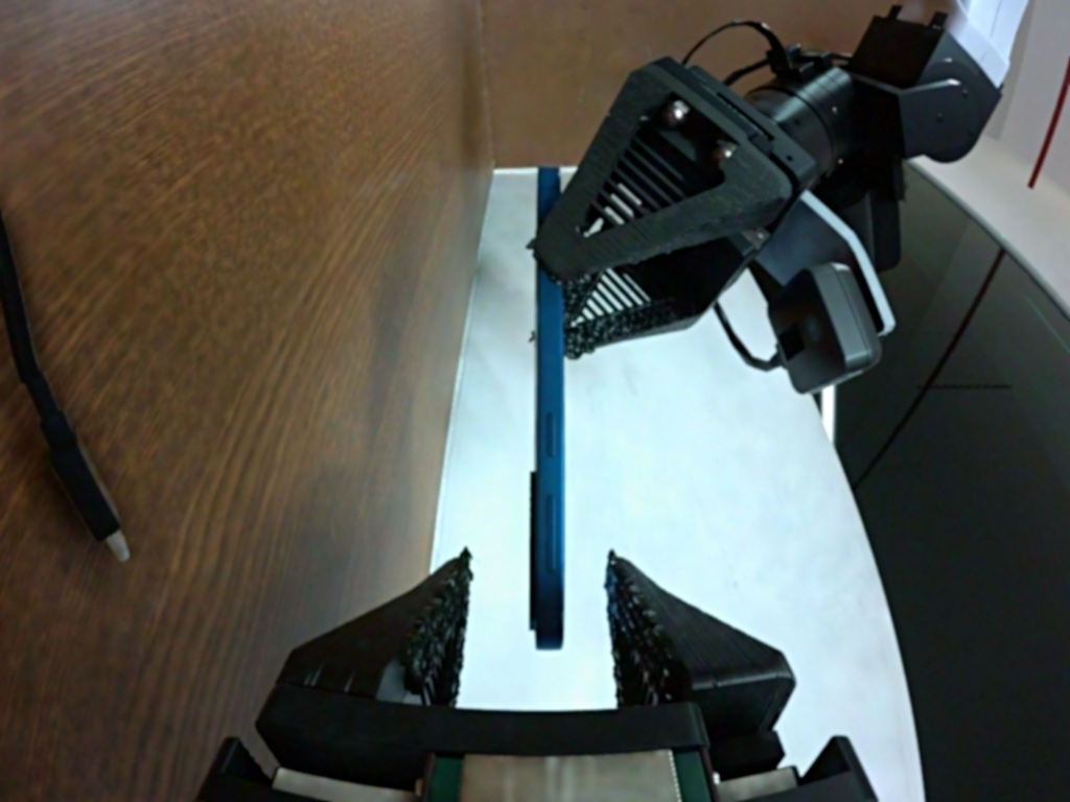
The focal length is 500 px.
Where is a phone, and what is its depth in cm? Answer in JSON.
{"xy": [548, 406], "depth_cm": 13.6}
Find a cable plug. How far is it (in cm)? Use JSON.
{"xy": [64, 455], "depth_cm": 5.4}
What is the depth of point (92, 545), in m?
0.067
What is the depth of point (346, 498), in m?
0.205
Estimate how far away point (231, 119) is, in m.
0.108
